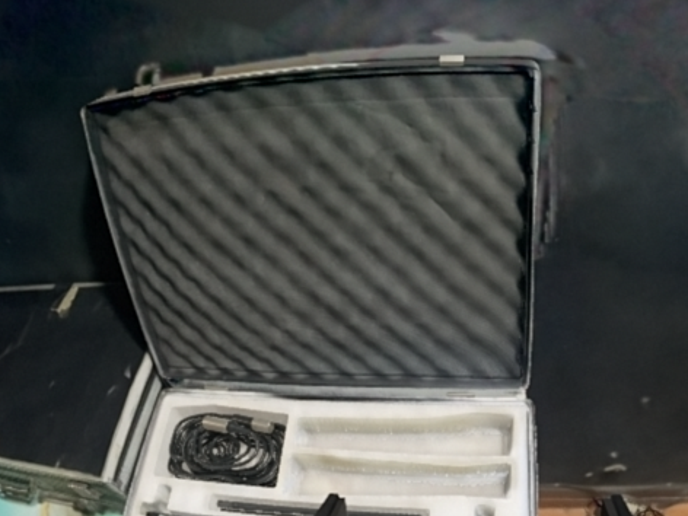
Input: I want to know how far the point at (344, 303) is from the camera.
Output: Approximately 69.0 centimetres
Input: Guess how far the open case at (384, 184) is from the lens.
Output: Approximately 60.8 centimetres
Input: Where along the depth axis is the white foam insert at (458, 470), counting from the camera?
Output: Approximately 63.8 centimetres
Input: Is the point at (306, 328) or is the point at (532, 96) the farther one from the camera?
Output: The point at (306, 328)
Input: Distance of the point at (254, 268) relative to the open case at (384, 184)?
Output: Approximately 19.5 centimetres
